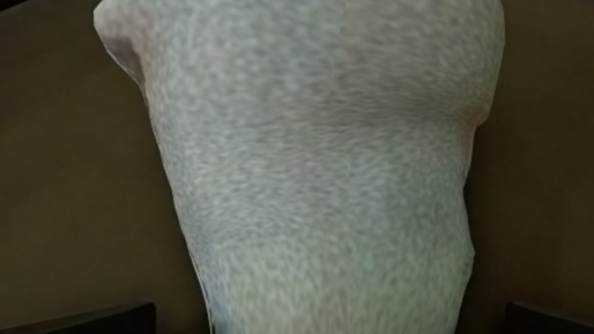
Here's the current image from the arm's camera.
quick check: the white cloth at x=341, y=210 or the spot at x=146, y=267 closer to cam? the white cloth at x=341, y=210
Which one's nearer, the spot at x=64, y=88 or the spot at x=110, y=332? the spot at x=110, y=332
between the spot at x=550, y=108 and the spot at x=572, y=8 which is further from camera the spot at x=572, y=8
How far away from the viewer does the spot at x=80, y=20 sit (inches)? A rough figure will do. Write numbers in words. nine inches
